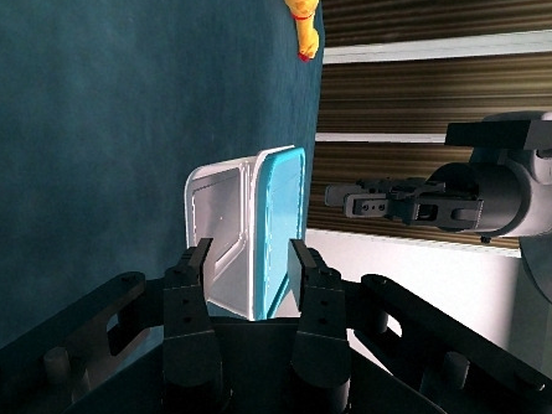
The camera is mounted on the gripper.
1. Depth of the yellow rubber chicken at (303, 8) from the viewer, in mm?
395 millimetres
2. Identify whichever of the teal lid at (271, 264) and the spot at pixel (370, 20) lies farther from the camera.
the spot at pixel (370, 20)
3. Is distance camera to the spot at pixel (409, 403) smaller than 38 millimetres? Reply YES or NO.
NO
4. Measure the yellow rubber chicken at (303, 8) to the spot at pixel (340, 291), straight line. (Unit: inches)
16.2 inches
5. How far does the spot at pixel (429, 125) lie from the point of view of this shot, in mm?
1344 millimetres
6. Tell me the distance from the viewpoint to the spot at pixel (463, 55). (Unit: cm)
101.0 centimetres
